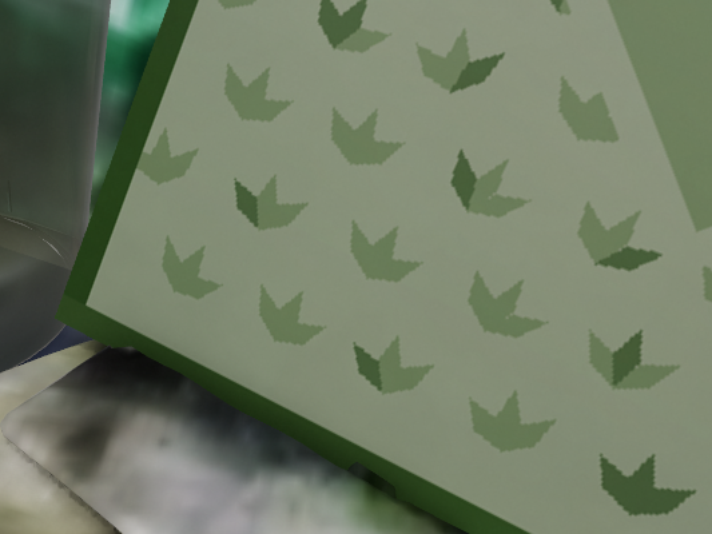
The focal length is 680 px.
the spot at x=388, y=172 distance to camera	121 mm
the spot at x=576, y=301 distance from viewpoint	113 mm
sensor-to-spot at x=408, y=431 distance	122 mm
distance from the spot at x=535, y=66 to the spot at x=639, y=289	40 mm
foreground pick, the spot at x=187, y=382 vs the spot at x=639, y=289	the spot at x=639, y=289
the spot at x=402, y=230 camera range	121 mm
